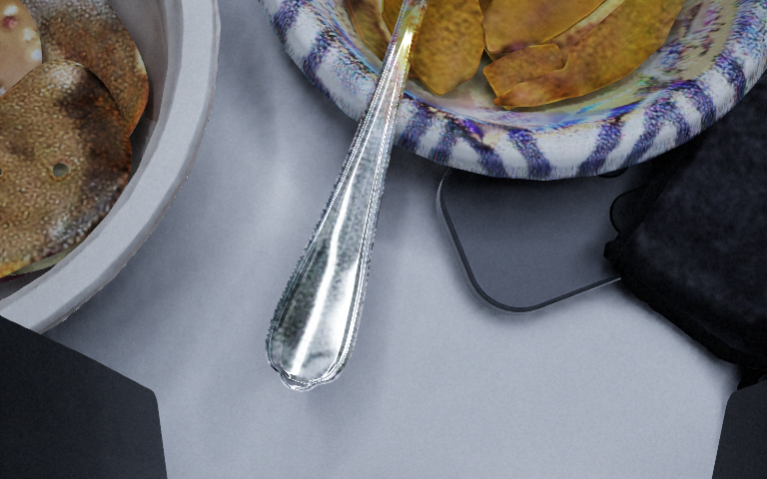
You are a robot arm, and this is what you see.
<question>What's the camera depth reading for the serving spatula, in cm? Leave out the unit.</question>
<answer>19</answer>
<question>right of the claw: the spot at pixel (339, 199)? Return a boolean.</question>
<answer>False</answer>
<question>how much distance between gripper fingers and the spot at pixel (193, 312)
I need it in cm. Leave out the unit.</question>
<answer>17</answer>
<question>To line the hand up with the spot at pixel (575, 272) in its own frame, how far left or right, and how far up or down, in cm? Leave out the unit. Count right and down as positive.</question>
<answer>(5, 5)</answer>
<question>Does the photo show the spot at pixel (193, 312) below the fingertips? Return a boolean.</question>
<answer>False</answer>
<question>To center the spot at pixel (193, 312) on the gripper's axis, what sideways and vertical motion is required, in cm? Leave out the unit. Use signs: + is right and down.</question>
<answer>(-6, 7)</answer>
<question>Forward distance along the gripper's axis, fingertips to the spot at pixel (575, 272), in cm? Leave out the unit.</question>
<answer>14</answer>
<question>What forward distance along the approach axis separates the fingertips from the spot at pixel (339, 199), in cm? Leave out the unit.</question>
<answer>12</answer>
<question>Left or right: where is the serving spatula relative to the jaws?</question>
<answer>left</answer>
